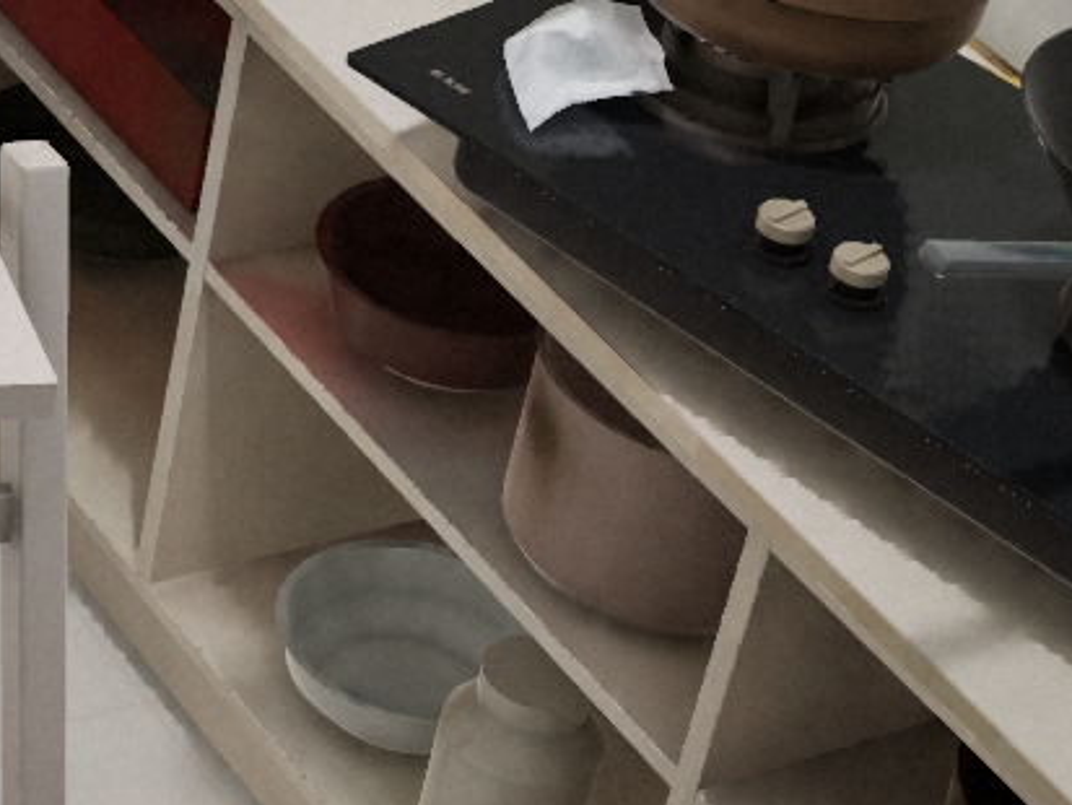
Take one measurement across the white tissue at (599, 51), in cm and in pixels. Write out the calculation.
Real span ≈ 10.8 cm
Opposite edges: (509, 77), (653, 36)
Apparent span = sqrt((653 - 509)^2 + (77 - 36)^2) = 150 px
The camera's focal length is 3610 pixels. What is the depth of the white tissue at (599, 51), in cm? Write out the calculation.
Depth = focal length * real span / apparent span = 3610 * 10.8 / 150 = 259.9 cm
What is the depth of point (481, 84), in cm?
249.7
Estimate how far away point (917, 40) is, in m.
2.427
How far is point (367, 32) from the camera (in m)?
2.746
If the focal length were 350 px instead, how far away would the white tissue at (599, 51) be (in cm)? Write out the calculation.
Depth = focal length * real span / apparent span = 350 * 10.8 / 150 = 25.2 cm
